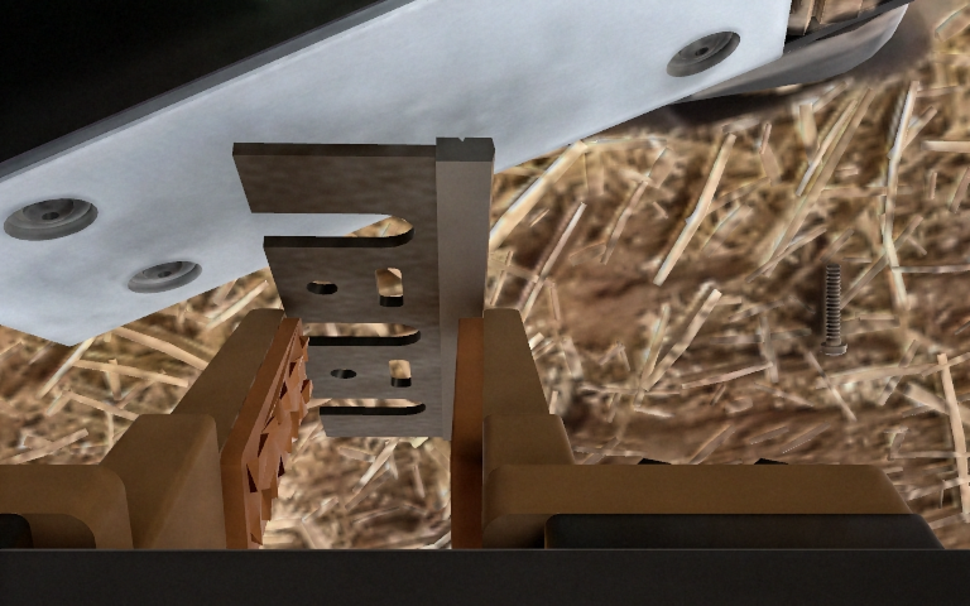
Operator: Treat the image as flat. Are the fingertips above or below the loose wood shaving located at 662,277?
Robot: In the image, the fingertips are below the loose wood shaving located at 662,277.
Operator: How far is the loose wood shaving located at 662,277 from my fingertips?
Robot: Looks like 17.8 centimeters.
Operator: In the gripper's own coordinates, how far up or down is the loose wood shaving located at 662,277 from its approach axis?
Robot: Move 4.7 centimeters down.
